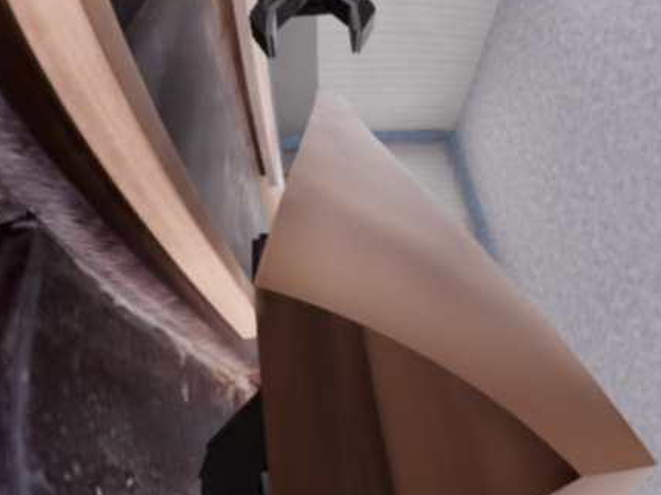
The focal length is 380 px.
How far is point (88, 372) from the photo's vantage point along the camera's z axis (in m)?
0.174

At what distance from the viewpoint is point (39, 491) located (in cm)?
10.6

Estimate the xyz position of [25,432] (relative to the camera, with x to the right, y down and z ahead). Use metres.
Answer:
(-0.134, 0.073, 0.112)

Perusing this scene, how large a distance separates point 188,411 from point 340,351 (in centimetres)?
18.0

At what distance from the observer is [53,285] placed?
0.156 meters

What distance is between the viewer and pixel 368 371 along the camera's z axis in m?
0.205

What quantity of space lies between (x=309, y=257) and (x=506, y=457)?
0.102ft

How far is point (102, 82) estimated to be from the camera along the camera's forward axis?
12.6cm

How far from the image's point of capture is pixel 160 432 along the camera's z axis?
0.796 feet

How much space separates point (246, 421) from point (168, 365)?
0.244 metres

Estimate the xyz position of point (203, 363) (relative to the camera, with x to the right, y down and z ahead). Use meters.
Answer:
(-0.137, 0.119, 0.375)

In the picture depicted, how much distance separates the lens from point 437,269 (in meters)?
0.028

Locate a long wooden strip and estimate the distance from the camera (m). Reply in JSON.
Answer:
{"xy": [151, 183], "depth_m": 0.185}

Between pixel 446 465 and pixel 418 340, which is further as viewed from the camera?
pixel 446 465

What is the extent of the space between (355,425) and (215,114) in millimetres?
478

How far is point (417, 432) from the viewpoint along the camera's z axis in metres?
0.081

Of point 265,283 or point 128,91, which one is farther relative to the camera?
point 128,91

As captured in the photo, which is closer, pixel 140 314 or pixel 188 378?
pixel 140 314
